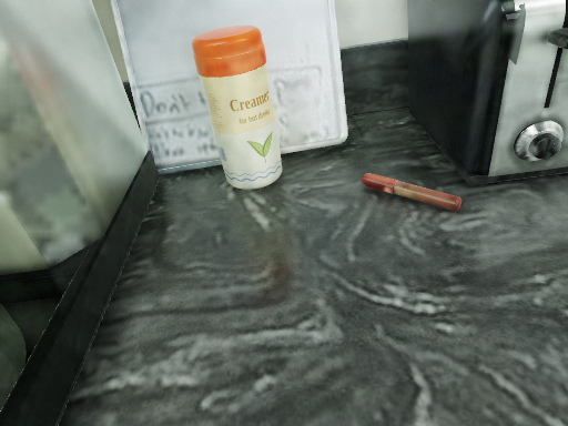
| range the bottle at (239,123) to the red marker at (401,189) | 0.186 metres. |
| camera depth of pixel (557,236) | 0.343 metres. |
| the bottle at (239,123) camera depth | 0.422 metres. |
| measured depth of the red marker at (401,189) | 0.414 metres. |
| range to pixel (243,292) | 0.339 metres. |
